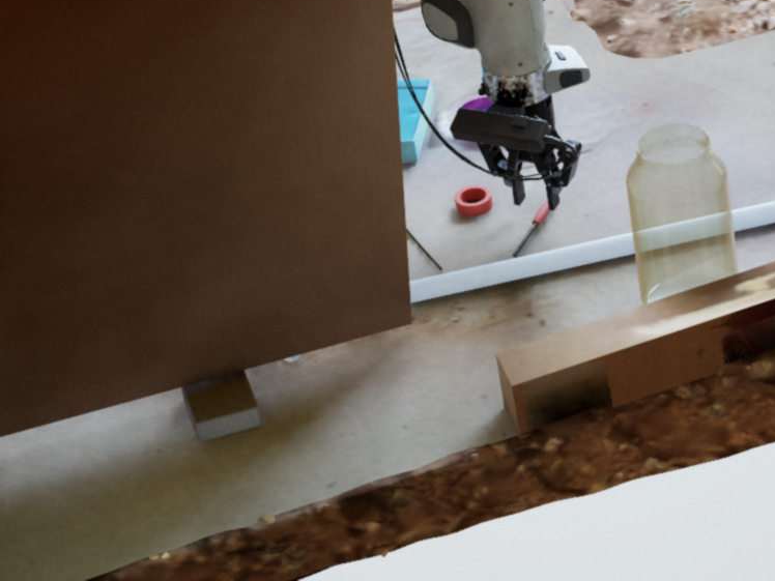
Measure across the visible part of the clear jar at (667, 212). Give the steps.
Physical size ≈ 12.3 cm
Edge pixels: (630, 217), (731, 204)
Size in pixels = √((731 − 630)² + (217 − 204)²) = 102 px
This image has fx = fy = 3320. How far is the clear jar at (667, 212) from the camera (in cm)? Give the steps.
Distance = focal length × physical size / size in pixels = 3320 × 12.3 / 102 = 400.4 cm
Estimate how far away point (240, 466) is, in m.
3.959
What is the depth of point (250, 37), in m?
3.652
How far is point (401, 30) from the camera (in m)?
4.751
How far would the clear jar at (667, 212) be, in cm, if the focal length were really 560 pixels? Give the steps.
Distance = focal length × physical size / size in pixels = 560 × 12.3 / 102 = 67.5 cm
